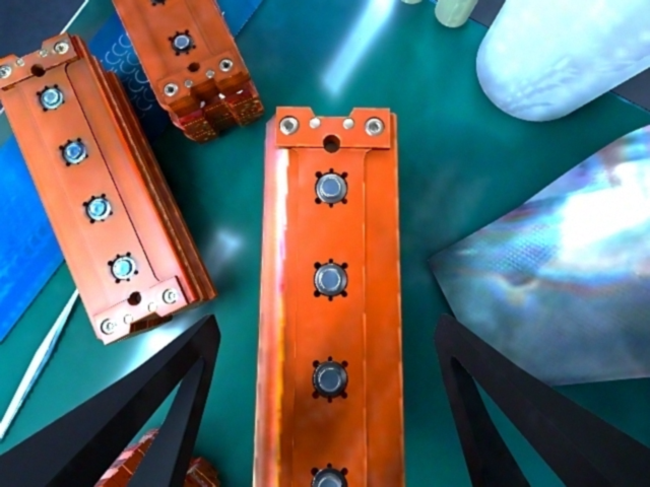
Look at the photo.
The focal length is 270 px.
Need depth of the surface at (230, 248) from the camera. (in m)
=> 0.207
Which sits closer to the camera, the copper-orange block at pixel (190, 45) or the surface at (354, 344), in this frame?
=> surface at (354, 344)
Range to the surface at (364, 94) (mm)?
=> 223
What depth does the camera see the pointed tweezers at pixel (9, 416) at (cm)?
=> 18.9
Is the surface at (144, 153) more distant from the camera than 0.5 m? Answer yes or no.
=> no
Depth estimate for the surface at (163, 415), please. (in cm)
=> 19.3
